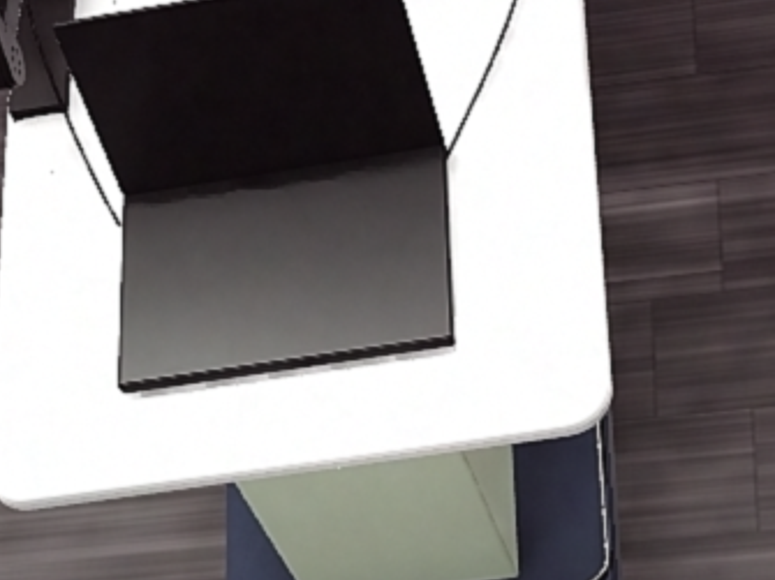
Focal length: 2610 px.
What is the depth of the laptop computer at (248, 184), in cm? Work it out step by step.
Physical size ≈ 37.9 cm
Opposite edges: (122, 207), (446, 150)
Apparent size = √((446 - 122)² + (207 - 150)²) = 329 px
Distance = focal length × physical size / apparent size = 2610 × 37.9 / 329 = 300.7 cm
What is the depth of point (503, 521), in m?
3.288
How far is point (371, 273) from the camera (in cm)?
286.1
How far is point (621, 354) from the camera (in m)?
3.645
